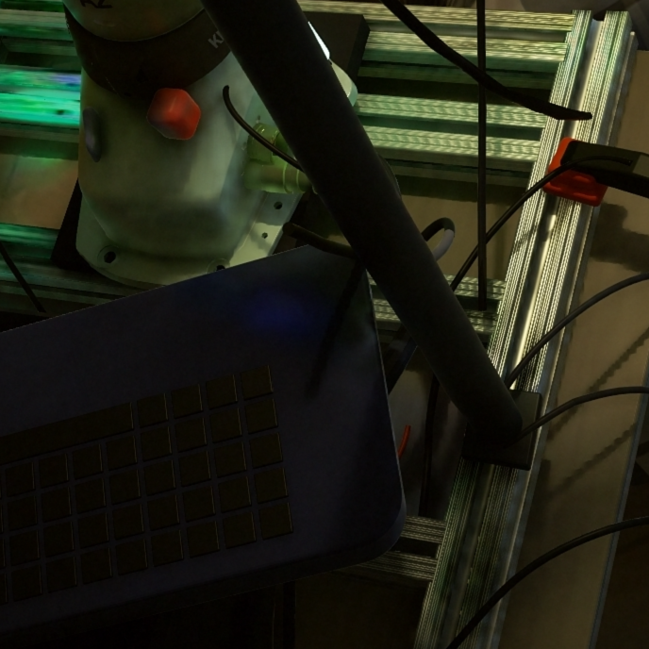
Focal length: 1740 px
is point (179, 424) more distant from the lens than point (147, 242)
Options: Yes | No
No
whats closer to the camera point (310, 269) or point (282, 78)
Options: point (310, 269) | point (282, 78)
point (282, 78)
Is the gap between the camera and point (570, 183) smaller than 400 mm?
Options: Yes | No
No
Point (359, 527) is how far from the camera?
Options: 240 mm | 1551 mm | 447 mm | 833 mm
833 mm
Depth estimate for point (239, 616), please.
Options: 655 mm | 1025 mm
1025 mm
